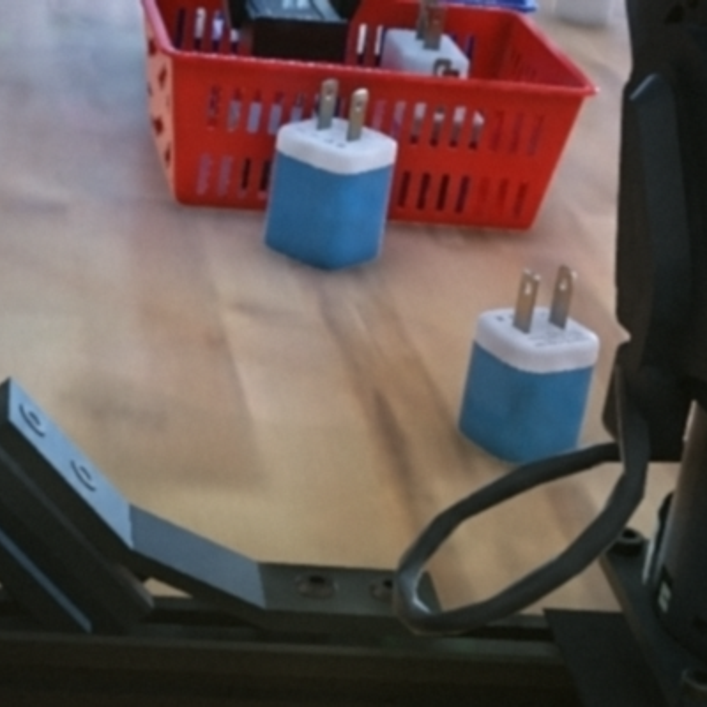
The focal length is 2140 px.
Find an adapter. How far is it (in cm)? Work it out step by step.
Location: (518, 372)
Edge pixels: (470, 351), (593, 376)
Size in the image = sqrt((593 - 470)^2 + (376 - 351)^2) = 126 px
Physical size: about 3.4 cm
Distance = focal length * physical size / size in the image = 2140 * 3.4 / 126 = 57.7 cm
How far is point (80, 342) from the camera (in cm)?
61.7
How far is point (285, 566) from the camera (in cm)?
45.8
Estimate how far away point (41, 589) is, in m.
0.432
